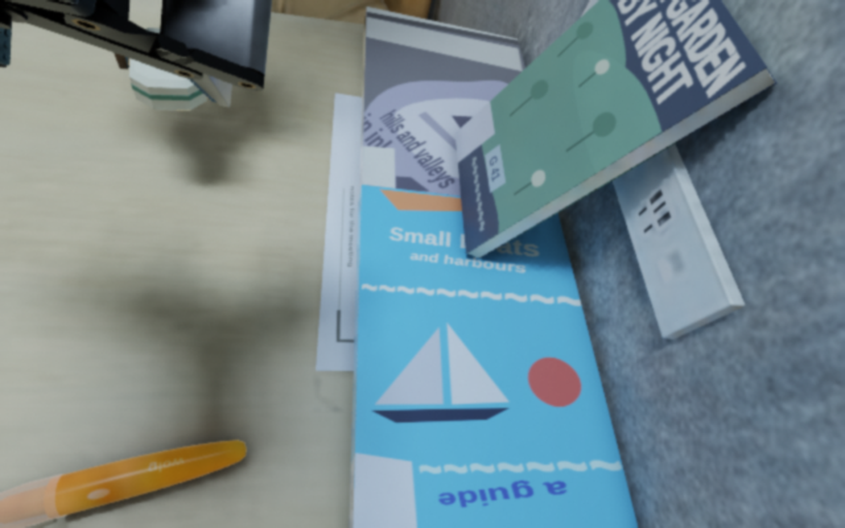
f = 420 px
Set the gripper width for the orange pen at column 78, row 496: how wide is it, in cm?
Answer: 2.0
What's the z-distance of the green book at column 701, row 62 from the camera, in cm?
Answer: 22.7
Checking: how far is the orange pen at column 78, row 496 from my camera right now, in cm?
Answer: 21.9
